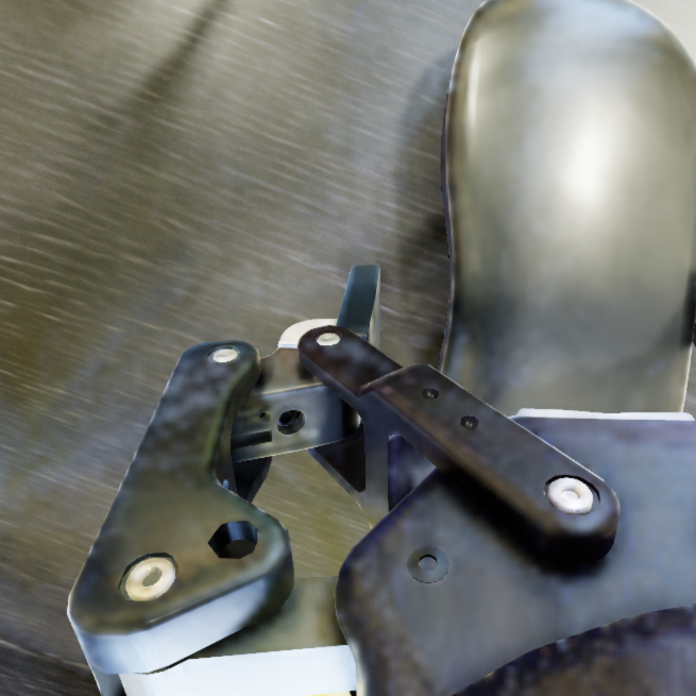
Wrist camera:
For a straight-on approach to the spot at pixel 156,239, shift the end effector 12cm left and 0cm up.
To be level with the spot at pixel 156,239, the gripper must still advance 3cm.
